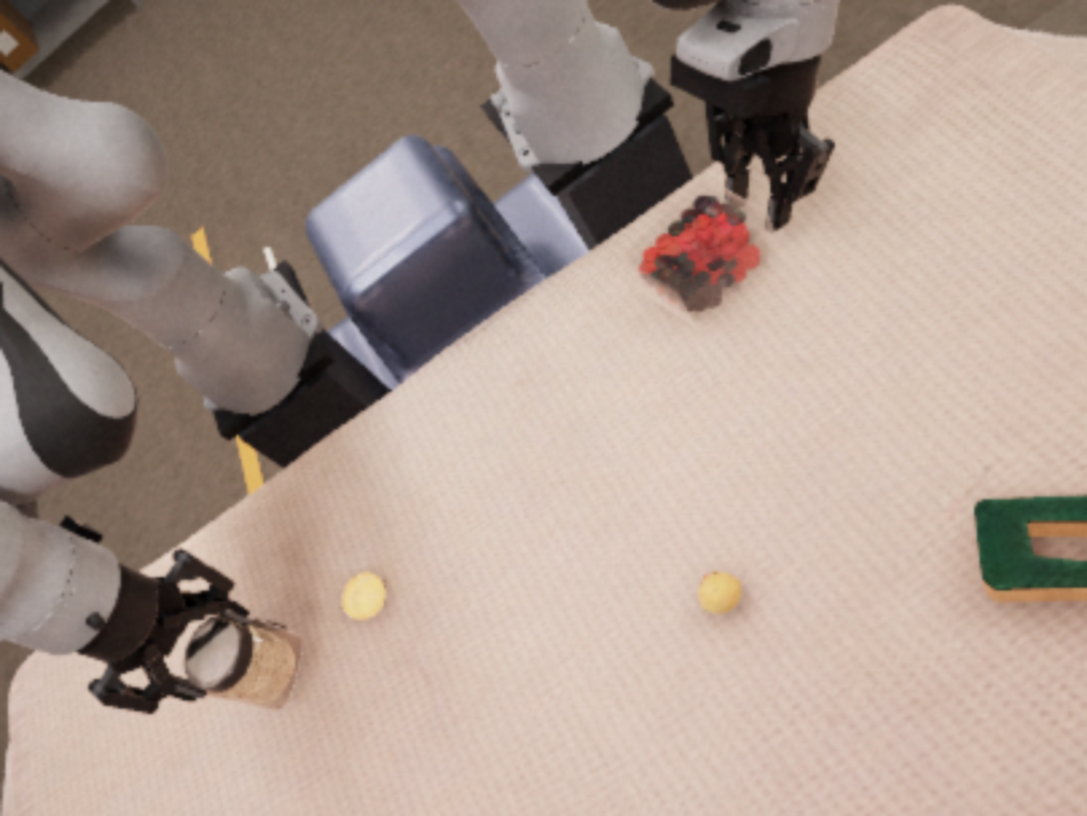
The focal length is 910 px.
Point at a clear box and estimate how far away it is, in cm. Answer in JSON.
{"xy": [699, 310], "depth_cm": 86.6}
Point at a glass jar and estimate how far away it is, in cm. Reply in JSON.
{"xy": [269, 669], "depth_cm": 83.5}
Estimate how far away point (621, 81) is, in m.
1.011
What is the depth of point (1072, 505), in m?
0.635
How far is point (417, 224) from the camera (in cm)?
110.9
